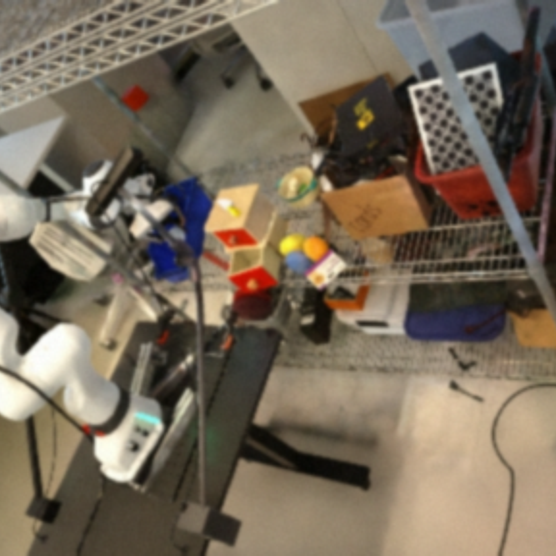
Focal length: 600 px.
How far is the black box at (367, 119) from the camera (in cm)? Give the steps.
Actual span: about 16.4 cm
Edges: (339, 138), (395, 101)
Span in the image = sqrt((395 - 339)^2 + (138 - 101)^2) = 67 px
Distance = focal length * actual span / span in the image = 600 * 16.4 / 67 = 146.9 cm
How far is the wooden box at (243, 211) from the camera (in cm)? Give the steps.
Actual span: about 20.8 cm
Edges: (230, 250), (253, 185)
Span in the image = sqrt((253 - 230)^2 + (250 - 185)^2) = 69 px
Distance = focal length * actual span / span in the image = 600 * 20.8 / 69 = 180.9 cm
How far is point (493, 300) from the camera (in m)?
1.770
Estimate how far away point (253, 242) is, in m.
1.719
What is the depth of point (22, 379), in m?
1.310
